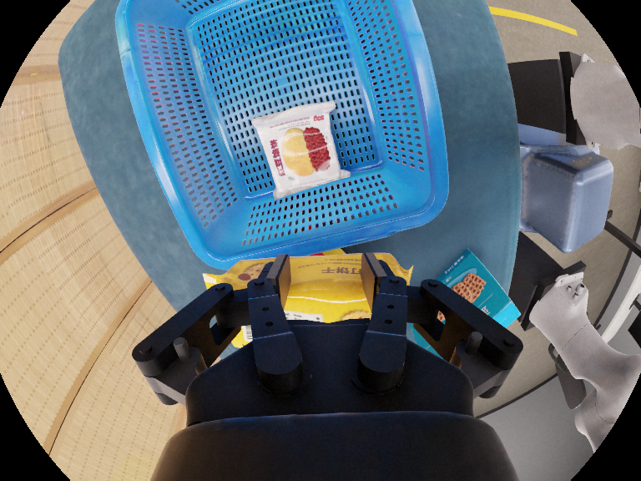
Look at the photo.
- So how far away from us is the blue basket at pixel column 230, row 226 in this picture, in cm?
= 27.0
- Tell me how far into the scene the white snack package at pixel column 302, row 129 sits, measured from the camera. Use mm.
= 240
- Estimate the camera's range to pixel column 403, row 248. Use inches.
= 13.9
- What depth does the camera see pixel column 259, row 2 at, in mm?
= 177
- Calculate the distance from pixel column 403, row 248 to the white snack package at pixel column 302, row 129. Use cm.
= 22.8
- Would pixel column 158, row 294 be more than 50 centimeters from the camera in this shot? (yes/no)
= yes
